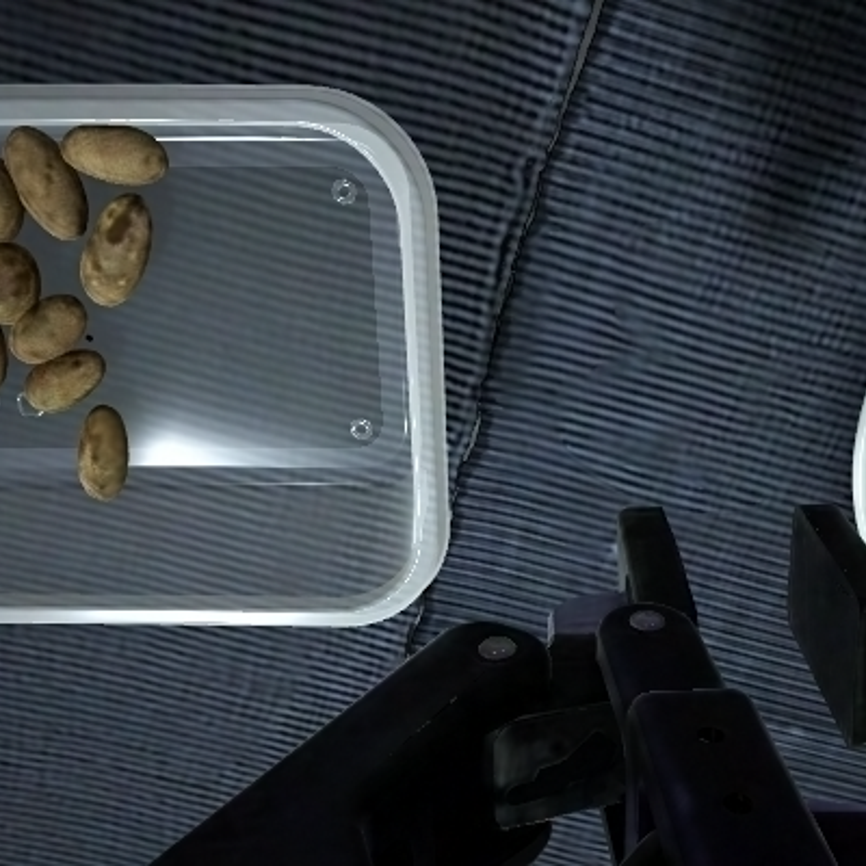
Relative to the camera, the spot at (776,27) sits at a depth of 20 centimetres.
The spot at (776,27) is positioned to the gripper's right.
